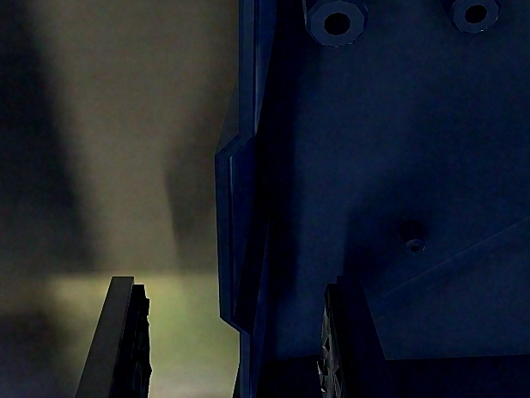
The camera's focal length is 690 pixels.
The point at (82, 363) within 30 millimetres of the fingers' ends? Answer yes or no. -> No.
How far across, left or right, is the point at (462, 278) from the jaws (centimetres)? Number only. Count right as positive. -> +5.1
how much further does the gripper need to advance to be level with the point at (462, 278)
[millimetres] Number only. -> 20
